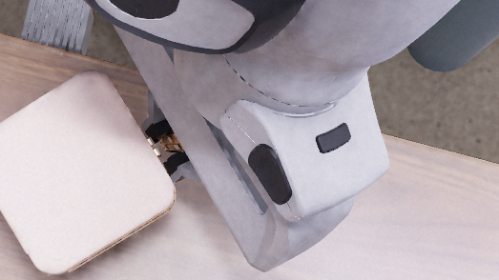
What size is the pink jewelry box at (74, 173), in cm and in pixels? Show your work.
Physical span ≈ 10.1 cm
Edge pixels: (31, 102), (117, 243)
Span in pixels = sqrt((117 - 31)^2 + (243 - 102)^2) = 165 px
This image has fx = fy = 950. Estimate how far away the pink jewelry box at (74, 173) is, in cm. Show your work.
Depth = focal length * physical span / span in pixels = 950 * 10.1 / 165 = 58.2 cm
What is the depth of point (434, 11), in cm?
38.1
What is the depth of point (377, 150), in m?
0.488
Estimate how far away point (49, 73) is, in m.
0.679
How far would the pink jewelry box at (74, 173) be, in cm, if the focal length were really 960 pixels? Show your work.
Depth = focal length * physical span / span in pixels = 960 * 10.1 / 165 = 58.8 cm
